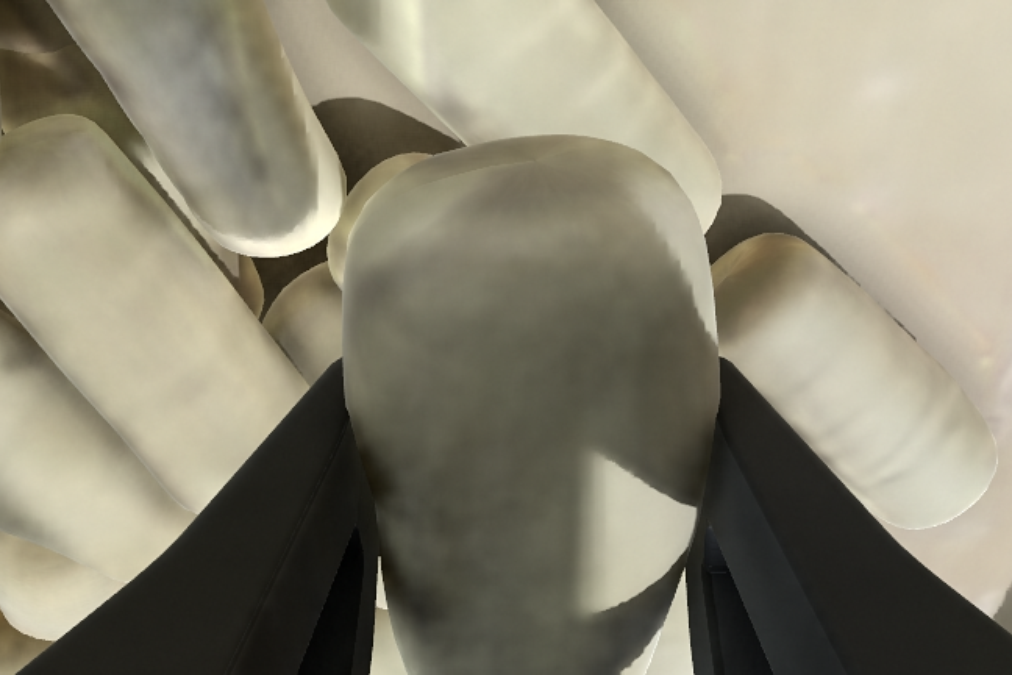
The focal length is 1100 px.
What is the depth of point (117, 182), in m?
0.149
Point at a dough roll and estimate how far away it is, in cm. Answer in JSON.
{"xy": [545, 547], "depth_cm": 8.4}
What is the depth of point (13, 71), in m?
0.157
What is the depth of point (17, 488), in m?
0.157
